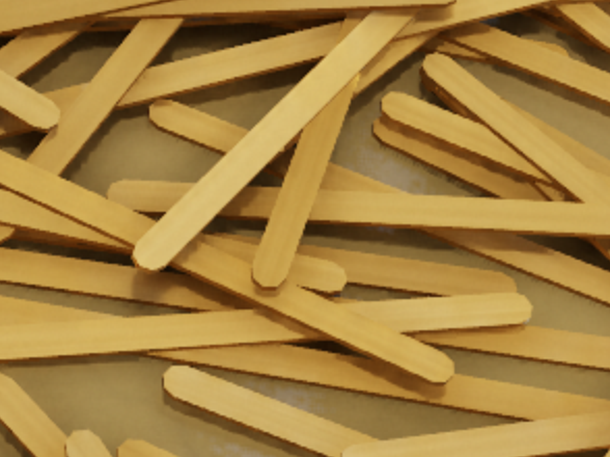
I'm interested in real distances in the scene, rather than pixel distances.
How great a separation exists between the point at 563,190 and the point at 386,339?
0.043 meters

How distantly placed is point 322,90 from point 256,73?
0.042 feet

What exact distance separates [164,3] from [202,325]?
0.056 metres

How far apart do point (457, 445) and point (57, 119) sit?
8.1 cm

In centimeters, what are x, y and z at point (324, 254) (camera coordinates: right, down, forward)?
(0.3, 0.4, 36.7)

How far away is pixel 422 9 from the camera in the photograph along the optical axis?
1.268ft

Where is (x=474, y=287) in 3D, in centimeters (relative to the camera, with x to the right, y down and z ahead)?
(2.7, 1.0, 37.0)

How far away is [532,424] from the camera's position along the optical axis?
357mm

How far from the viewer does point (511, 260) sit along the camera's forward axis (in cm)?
37.4

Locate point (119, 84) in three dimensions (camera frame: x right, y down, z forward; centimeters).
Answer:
(-3.0, -2.3, 36.9)

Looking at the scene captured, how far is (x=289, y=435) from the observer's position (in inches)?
13.74

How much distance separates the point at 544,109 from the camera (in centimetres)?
39.2

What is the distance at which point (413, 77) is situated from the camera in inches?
15.36

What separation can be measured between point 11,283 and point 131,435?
3.1 centimetres

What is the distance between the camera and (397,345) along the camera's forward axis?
0.356 meters

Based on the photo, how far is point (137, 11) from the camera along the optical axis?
37.3cm

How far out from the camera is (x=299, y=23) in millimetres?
388
